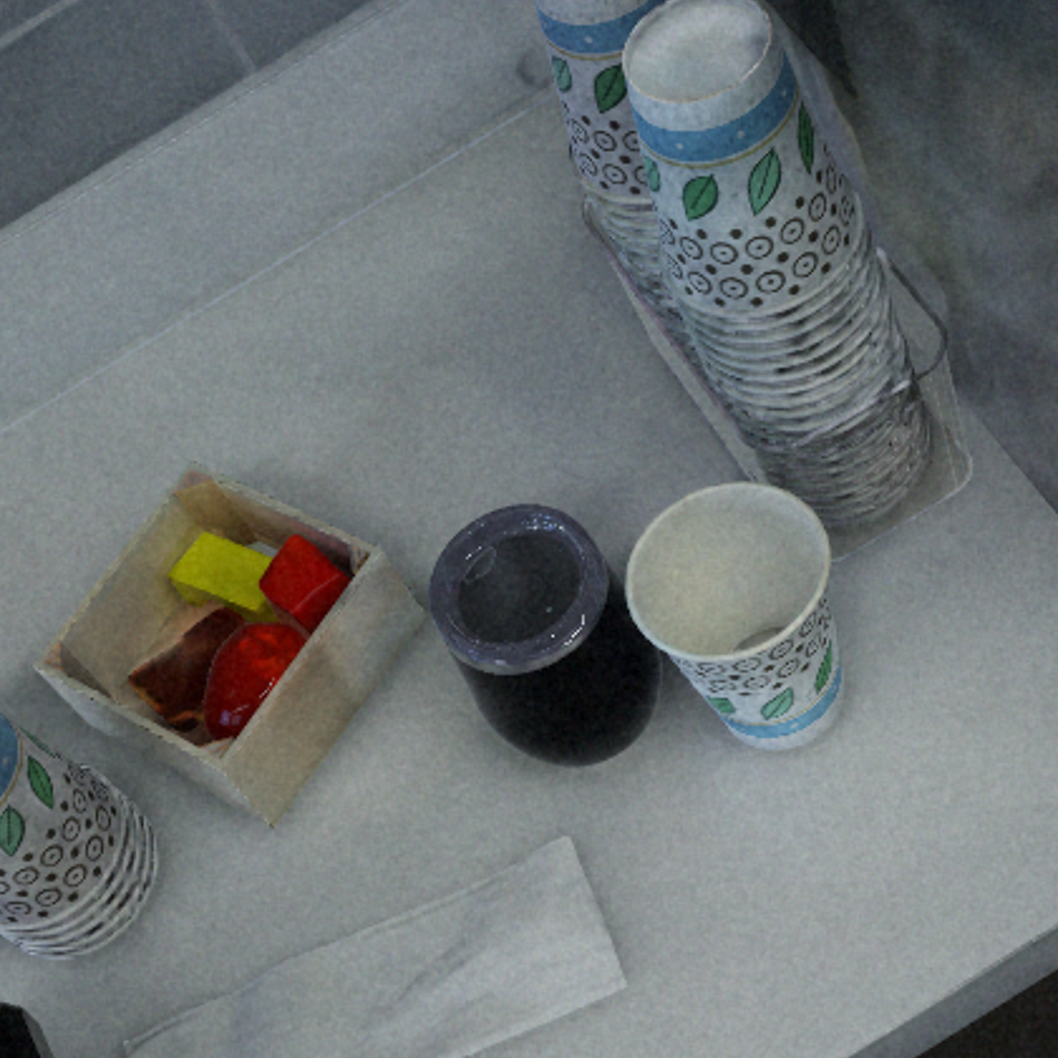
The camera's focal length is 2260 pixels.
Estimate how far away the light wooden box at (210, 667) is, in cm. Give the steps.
Real span ≈ 14.4 cm
Edge pixels: (146, 757), (316, 519)
Span in pixels = √((316 − 146)² + (757 − 519)²) = 292 px
Depth = focal length × real span ÷ span in pixels = 2260 × 14.4 ÷ 292 = 111.5 cm
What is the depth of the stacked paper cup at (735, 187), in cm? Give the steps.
Real span ≈ 13.4 cm
Edge pixels: (648, 12), (795, 306)
Span in pixels = √((795 − 648)² + (306 − 12)²) = 329 px
Depth = focal length × real span ÷ span in pixels = 2260 × 13.4 ÷ 329 = 92.0 cm
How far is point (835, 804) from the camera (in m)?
1.017
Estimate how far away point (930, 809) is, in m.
1.002
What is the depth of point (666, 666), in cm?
108.0
